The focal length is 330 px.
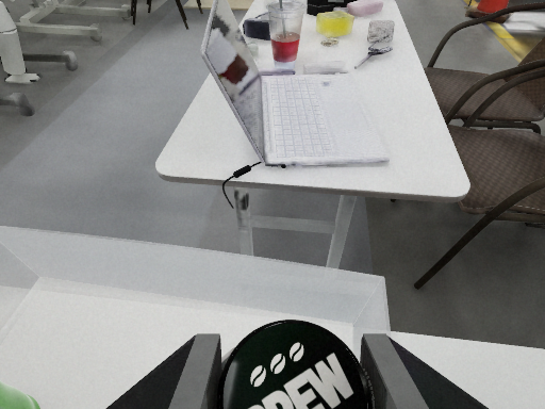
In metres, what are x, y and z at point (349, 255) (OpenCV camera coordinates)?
(0.308, 0.202, 1.310)

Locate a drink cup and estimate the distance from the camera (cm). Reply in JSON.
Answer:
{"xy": [281, 21], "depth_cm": 82.2}

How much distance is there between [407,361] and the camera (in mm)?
76

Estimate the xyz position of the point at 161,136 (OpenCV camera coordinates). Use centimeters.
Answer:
(-63.6, -38.7, 188.0)

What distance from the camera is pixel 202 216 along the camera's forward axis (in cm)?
145.5

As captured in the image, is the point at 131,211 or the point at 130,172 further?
the point at 130,172

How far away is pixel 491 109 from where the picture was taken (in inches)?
51.26

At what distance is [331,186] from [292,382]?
1.749 ft

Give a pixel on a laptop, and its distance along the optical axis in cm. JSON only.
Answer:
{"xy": [283, 111], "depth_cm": 74.9}

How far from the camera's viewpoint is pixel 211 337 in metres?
0.084

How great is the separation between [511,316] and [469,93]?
2.568ft

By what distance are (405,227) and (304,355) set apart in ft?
4.735

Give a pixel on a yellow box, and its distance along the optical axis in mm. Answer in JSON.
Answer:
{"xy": [339, 19], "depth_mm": 1059}

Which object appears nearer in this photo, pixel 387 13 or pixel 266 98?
pixel 266 98

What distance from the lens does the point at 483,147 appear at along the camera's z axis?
3.723ft

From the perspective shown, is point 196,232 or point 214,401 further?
point 196,232

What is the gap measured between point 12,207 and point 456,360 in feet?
5.960

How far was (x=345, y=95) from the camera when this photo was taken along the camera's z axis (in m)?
0.799

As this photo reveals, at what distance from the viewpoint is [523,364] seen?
0.930 feet

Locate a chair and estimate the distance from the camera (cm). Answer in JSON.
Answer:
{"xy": [508, 185], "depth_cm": 100.0}

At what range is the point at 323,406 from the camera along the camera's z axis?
0.073 metres
